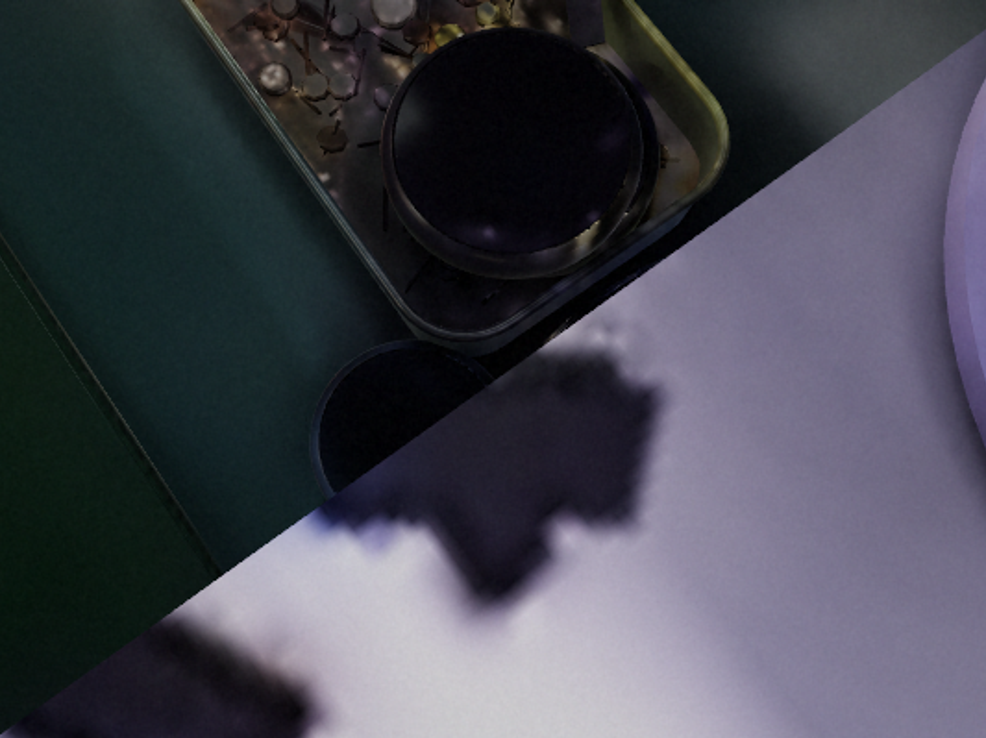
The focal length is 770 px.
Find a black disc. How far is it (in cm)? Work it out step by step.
Location: (507, 108)
Edges: (420, 61), (603, 244)
Apparent span = sqrt((603 - 420)**2 + (244 - 61)**2) = 259 px
True span ~ 3.7 cm
Distance = focal length * true span / apparent span = 770 * 3.7 / 259 = 11.0 cm
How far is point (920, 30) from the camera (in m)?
0.138
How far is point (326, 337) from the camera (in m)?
0.129
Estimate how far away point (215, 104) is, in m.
0.137
